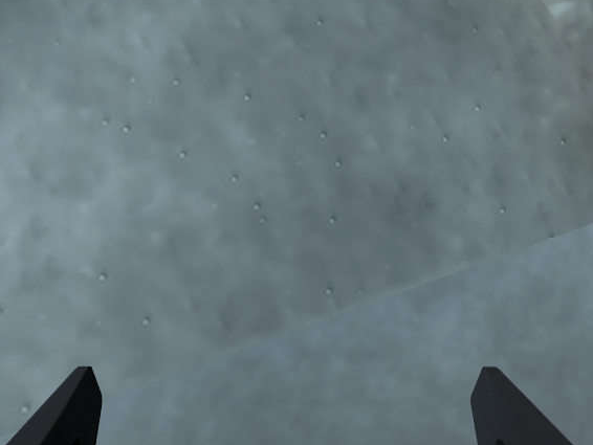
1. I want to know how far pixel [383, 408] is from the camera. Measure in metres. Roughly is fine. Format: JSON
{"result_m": 0.35}
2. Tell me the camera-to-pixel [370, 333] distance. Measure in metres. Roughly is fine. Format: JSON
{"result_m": 0.36}
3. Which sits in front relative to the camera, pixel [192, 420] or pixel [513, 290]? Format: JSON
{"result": "pixel [192, 420]"}
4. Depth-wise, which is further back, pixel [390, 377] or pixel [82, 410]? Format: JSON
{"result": "pixel [390, 377]"}
